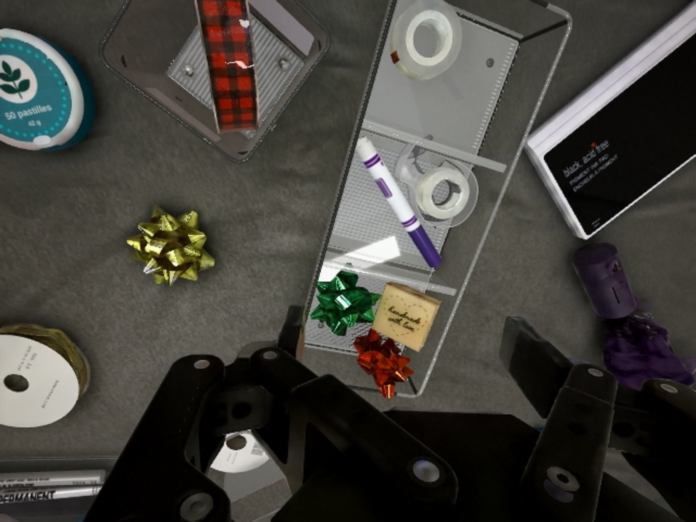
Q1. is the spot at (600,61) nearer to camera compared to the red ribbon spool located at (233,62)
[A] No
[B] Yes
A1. A

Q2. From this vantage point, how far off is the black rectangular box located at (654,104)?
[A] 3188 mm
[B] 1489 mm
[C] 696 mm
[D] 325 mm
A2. D

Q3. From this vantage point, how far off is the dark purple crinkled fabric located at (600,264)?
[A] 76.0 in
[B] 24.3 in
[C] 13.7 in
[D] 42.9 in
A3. C

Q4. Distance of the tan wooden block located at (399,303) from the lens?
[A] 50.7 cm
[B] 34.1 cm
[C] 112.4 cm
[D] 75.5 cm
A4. B

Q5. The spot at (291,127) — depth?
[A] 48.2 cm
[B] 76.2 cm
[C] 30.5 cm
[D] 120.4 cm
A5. C

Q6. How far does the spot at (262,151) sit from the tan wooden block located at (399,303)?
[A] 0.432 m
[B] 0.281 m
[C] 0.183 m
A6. C

